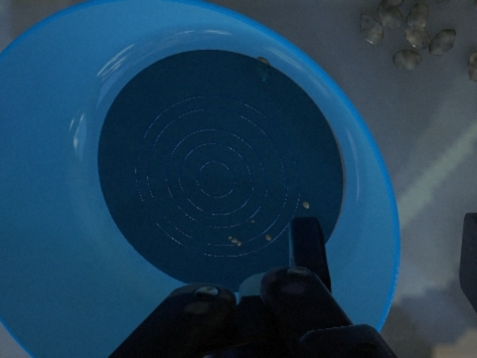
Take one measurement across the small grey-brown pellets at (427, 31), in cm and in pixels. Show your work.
Actual span: about 1.5 cm
Endpoints: (408, 14), (448, 50)
Span in the image = sqrt((448 - 408)^2 + (50 - 14)^2) = 54 px
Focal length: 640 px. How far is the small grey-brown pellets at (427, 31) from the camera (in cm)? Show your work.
Distance = focal length * actual span / span in the image = 640 * 1.5 / 54 = 17.8 cm
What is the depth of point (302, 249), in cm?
14.5
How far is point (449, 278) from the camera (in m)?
0.201
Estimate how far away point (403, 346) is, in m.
0.212
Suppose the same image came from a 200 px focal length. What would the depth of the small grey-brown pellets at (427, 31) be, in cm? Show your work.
Distance = focal length * actual span / span in the image = 200 * 1.5 / 54 = 5.6 cm
